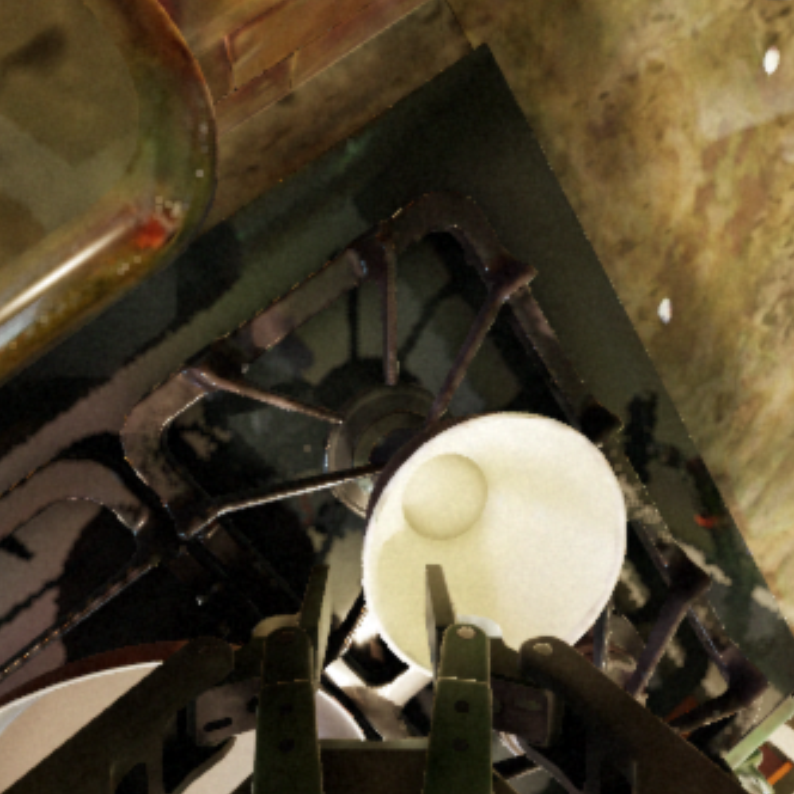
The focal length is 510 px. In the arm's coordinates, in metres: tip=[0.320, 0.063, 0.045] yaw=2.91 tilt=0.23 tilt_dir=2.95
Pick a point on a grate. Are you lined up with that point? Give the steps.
Grate: pixel (254, 333)
Going straight down, the gripper lands at: (369, 571)
Error right in the picture ≈ -0.040 m
Error up in the picture ≈ 0.086 m
Picture right, in the arm's axes = (cos(yaw), sin(yaw)) = (cos(2.91), sin(2.91)) = (-0.973, 0.230)
Picture up, in the arm's axes = (-sin(yaw), cos(yaw)) = (-0.230, -0.973)
Move = error right * picture right + error up * picture up = -0.040 * (-0.973, 0.230) + 0.086 * (-0.230, -0.973) = (0.019, -0.093) m
Goal = tip + move = (0.320, 0.063) + (0.019, -0.093) = (0.339, -0.030) m
Distance to move = sqrt(0.019^2 + (-0.093)^2) = 0.095 m
Lined up (within 0.02 m)? 0.095 >= 0.02, so no
